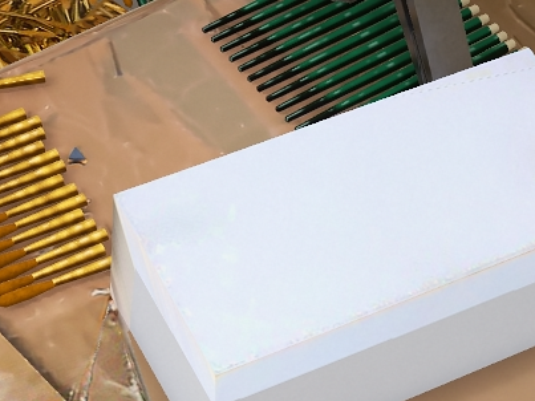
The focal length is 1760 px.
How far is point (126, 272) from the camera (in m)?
0.797
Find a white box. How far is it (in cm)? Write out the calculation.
Position in the image: (459, 229)
Endpoints: (325, 119), (436, 386)
Size in pixels = sqrt((436 - 325)**2 + (386 - 119)**2) = 289 px
Actual size ~ 13.3 cm
Depth = focal length * actual size / size in pixels = 1760 * 13.3 / 289 = 81.0 cm
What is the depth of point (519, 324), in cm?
81.7
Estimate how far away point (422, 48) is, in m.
0.890
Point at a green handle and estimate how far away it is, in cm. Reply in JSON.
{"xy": [361, 24], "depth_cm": 95.7}
